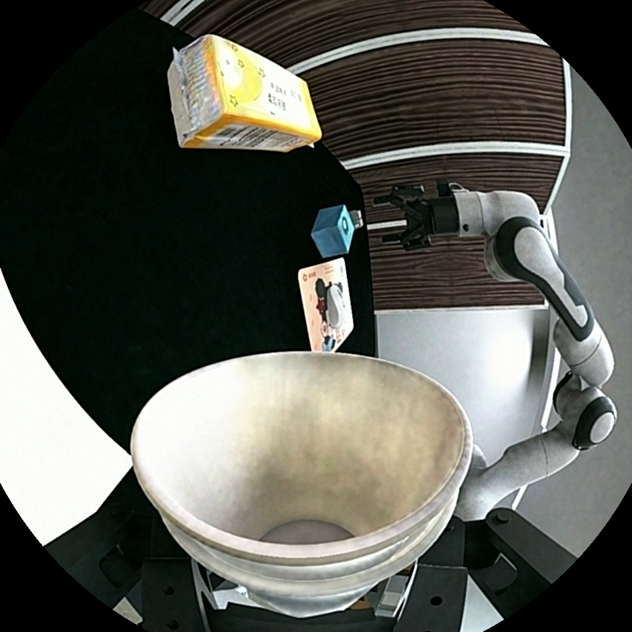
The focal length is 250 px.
Q: How much distance separates the camera from the white mouse at (x=336, y=313)? No need to be exact.
A: 54 cm
Q: How much distance separates the camera from the yellow tissue pack at (x=247, y=94)? No need to be exact.
A: 19 cm
Q: How much distance separates the camera from the small blue box at (x=334, y=234)? No need to be exact.
A: 48 cm
Q: How much distance separates the camera from the spot at (x=201, y=374)? No need to be exact.
A: 7 cm
Q: How much distance separates the camera from the spot at (x=207, y=378)? No need to be exact.
A: 7 cm
Q: How much distance separates the camera from the spot at (x=421, y=156)? No need to be exact.
A: 81 cm
